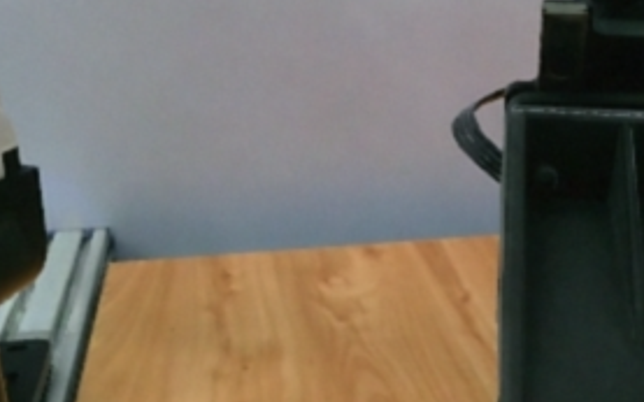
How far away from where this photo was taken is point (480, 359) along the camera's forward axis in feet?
1.62

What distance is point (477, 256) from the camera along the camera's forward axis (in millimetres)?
642

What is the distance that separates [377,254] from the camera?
0.65m

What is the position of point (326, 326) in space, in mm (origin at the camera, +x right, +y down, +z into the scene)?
(5, 87, 541)

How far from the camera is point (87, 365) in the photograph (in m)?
0.51

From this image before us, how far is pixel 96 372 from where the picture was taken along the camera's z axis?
0.50 metres

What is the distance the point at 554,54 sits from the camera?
0.15m

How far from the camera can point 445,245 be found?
0.67m

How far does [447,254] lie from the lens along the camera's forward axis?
648 millimetres

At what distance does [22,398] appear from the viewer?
446 millimetres
